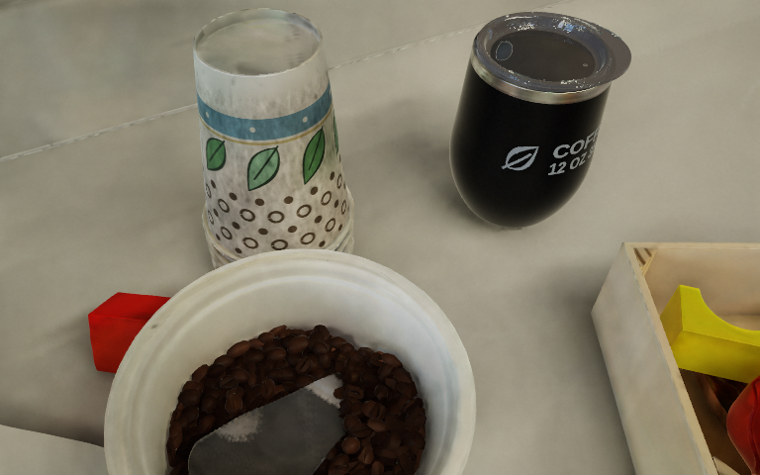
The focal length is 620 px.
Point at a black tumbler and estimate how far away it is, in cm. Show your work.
Location: (536, 163)
Opposite edges: (454, 120), (592, 155)
Size in pixels = sqrt((592 - 454)**2 + (155 - 120)**2) = 142 px
Real size ~ 8.4 cm
Depth = focal length * real size / size in pixels = 620 * 8.4 / 142 = 36.7 cm
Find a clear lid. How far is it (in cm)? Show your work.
Location: (535, 59)
Opposite edges: (476, 41), (630, 63)
Size in pixels = sqrt((630 - 476)**2 + (63 - 41)**2) = 156 px
Real size ~ 8.3 cm
Depth = focal length * real size / size in pixels = 620 * 8.3 / 156 = 33.0 cm
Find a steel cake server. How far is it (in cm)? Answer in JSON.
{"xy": [298, 415], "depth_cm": 29.4}
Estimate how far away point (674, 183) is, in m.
0.448
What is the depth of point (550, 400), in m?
0.331
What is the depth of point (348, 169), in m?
0.448
